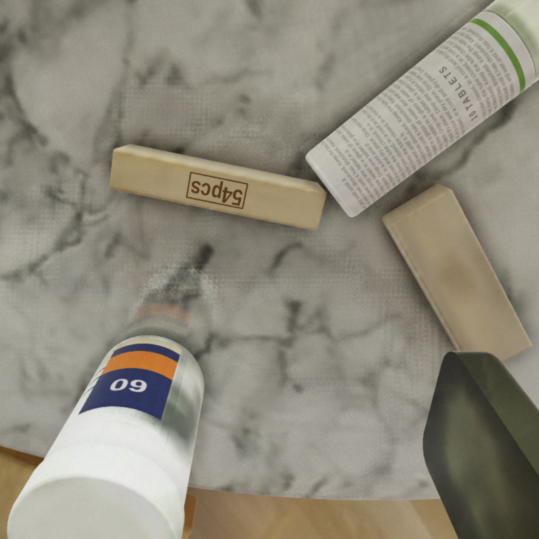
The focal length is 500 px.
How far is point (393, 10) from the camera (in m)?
0.17
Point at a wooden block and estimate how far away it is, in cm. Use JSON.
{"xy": [444, 276], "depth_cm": 19.2}
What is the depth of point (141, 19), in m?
0.18
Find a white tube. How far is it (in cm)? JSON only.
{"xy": [365, 154], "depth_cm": 16.5}
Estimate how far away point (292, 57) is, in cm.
18.2
